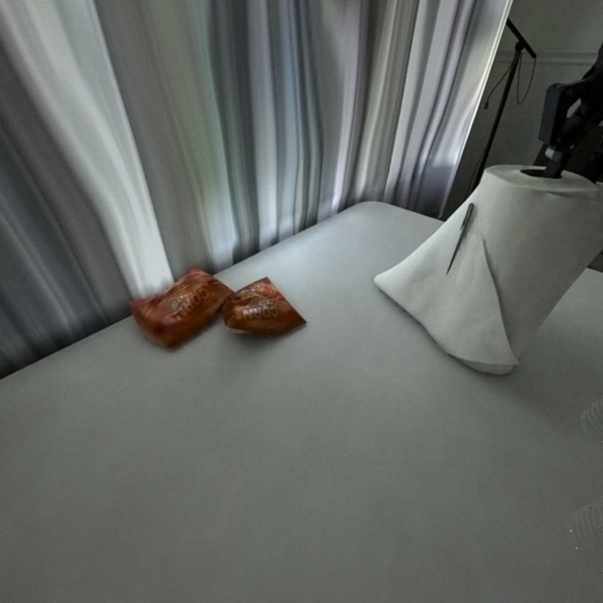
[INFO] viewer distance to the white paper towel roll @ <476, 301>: 40.7cm
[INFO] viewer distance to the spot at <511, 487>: 35.2cm
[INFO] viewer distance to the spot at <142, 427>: 40.6cm
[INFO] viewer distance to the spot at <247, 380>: 45.7cm
